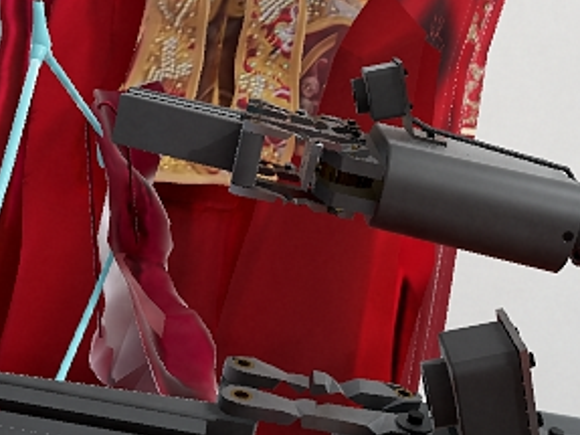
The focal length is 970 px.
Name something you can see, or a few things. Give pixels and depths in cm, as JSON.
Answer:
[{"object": "light blue wire", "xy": [39, 29], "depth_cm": 33.1}]

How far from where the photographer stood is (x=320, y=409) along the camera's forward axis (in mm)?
258

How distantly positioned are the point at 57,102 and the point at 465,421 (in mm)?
589

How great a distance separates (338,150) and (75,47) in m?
0.380

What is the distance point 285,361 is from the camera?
85.3cm

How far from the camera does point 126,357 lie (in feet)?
1.831

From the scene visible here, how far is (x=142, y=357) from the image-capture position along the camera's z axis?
1.788 ft

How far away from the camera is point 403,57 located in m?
0.821

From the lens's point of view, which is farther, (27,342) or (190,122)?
(27,342)

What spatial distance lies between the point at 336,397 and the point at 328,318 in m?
0.079

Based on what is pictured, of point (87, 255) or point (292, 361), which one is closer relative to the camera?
point (87, 255)

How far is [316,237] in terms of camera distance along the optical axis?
84.0 centimetres

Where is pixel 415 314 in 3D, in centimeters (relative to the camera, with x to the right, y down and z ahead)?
(12.5, 9.7, 96.6)

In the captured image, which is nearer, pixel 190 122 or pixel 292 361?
pixel 190 122

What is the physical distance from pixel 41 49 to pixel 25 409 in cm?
13.7

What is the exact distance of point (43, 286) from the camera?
2.557 feet

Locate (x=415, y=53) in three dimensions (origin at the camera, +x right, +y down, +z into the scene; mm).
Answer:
(106, -139, 825)

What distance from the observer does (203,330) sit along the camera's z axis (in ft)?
1.567
